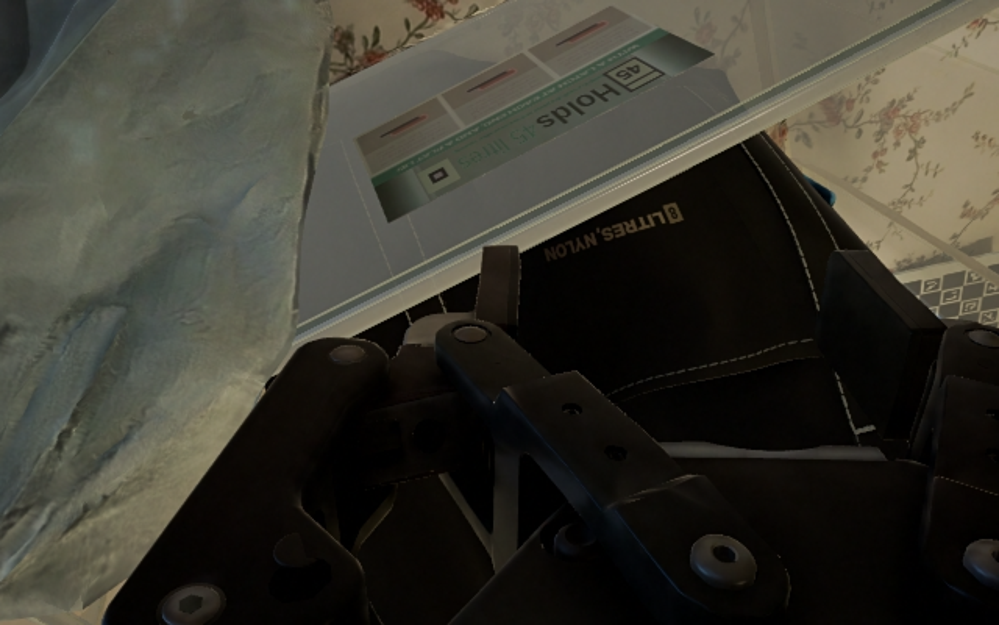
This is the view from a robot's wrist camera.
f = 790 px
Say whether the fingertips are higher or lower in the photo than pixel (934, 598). Higher
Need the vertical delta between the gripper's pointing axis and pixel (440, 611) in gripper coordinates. Down by 0.237m
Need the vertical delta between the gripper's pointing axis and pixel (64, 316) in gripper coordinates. Down by 0.041m
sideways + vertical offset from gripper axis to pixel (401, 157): Left by 0.085m; down by 0.029m
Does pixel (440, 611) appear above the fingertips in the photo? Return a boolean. False
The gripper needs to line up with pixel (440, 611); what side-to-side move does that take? Left by 0.067m
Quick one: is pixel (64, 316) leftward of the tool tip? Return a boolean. True
